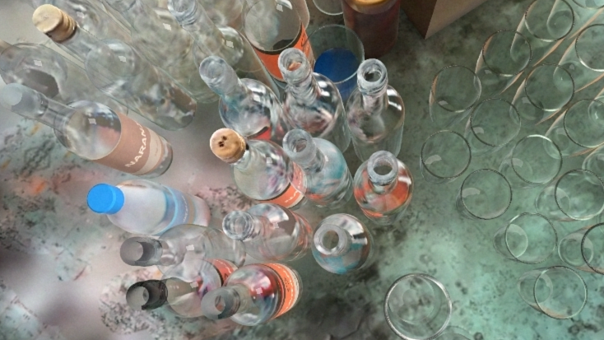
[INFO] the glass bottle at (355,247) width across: 6.5 centimeters
